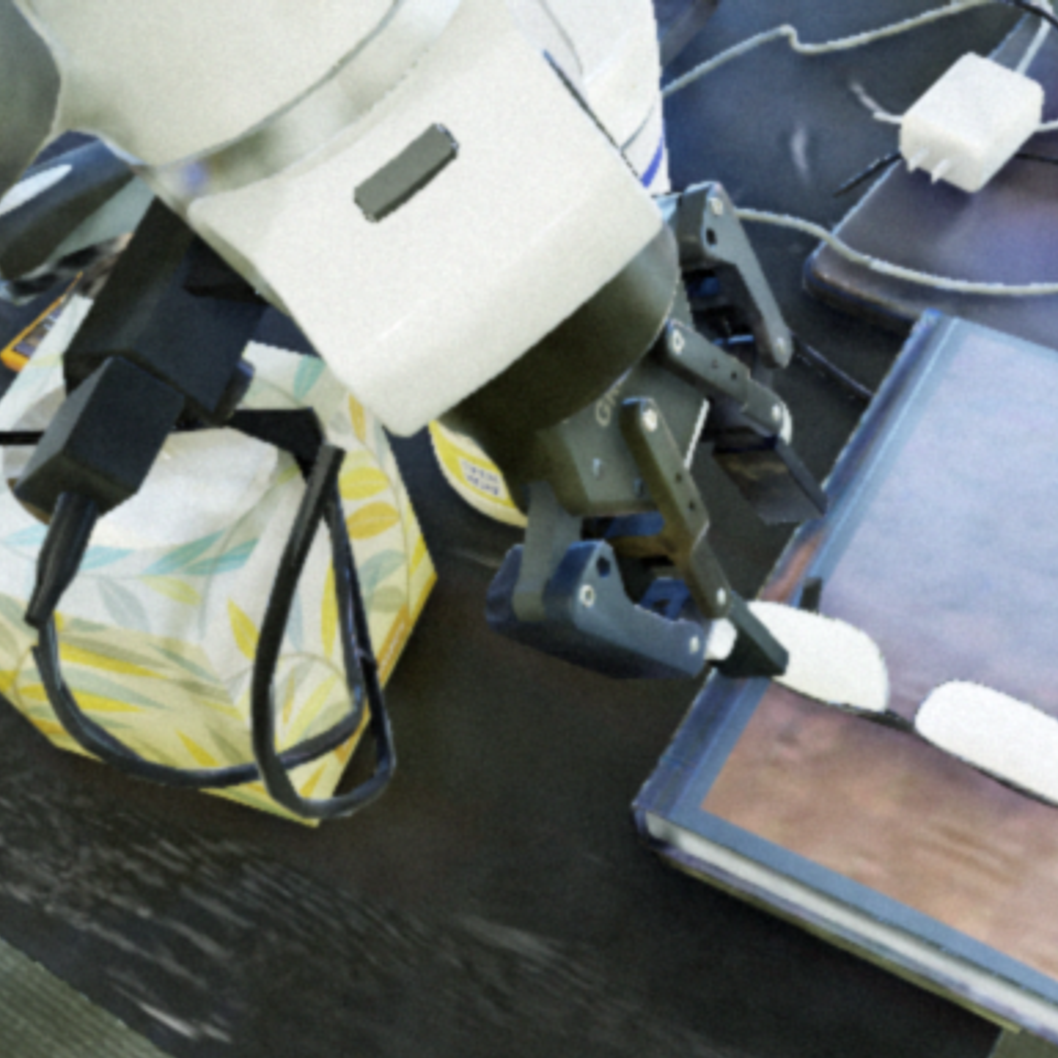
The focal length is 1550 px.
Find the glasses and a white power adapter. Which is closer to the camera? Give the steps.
Glasses: pixel (1020, 740), depth: about 49.2 cm
White power adapter: pixel (993, 122), depth: about 67.9 cm
Comparison: 49.2 < 67.9
Answer: glasses
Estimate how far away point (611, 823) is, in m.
0.557
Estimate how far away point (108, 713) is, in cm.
52.8
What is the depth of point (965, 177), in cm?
69.0
